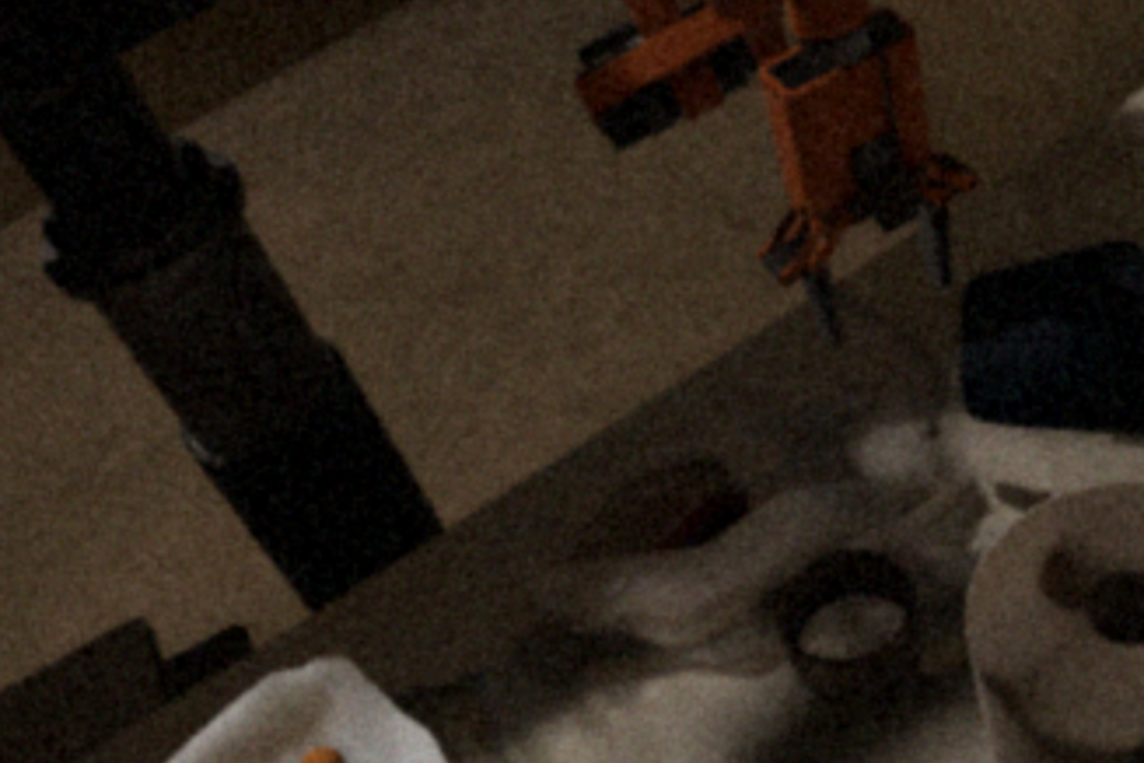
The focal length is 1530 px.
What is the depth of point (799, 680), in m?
0.95
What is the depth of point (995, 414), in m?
1.04
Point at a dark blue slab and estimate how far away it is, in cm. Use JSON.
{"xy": [1107, 337], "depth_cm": 105.5}
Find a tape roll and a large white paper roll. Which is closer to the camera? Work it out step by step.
Tape roll: at (890, 586), depth ≈ 95.8 cm
Large white paper roll: at (1100, 652), depth ≈ 66.2 cm
Depths: 66.2 < 95.8
Closer: large white paper roll
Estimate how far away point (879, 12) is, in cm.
85.7
